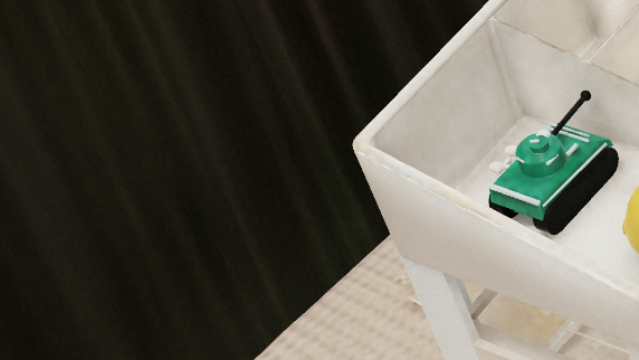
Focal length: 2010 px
Input: Is the point at column 98, row 133 at less than 30 in from the camera? (yes/no)
Output: no
Input: Depth comparison between the green toy tank at column 571, row 157 and the point at column 184, row 131: which is farther?
Output: point at column 184, row 131
Input: From where this photo was taken, how far away is the point at column 50, row 290 (inches)? Digits only.
Output: 45.6
Input: What's the camera's distance to the point at column 521, row 124 (inches)? Digits only.
Output: 35.6
Input: What distance is the point at column 108, row 176 from the camera at (inches)? Digits only.
Output: 44.4
Input: The point at column 170, row 132 from the green toy tank at column 571, row 157, distance (inches)? Digits only.
Output: 13.7
Input: Tell me the distance from the viewpoint to the point at column 535, row 350. Report lengths in inches. Digits only.
Output: 34.9
